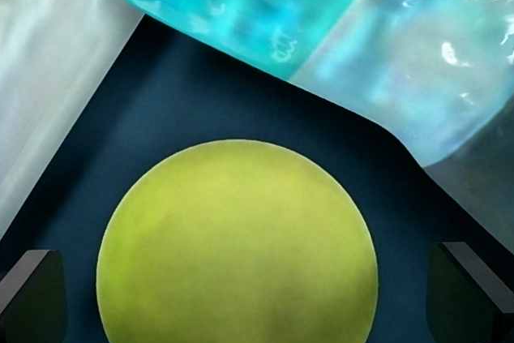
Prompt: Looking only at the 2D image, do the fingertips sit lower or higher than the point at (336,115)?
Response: Lower.

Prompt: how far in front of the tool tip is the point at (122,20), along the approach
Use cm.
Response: Roughly 0.8 centimetres.

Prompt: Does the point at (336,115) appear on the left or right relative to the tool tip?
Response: Right.

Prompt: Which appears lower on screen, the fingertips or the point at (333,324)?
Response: The point at (333,324).

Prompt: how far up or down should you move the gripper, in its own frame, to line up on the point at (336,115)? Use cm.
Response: Up 3.3 centimetres.

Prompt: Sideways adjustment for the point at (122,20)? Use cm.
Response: Left 2.9 centimetres.

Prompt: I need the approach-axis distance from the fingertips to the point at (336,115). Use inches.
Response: Roughly 1.4 inches.

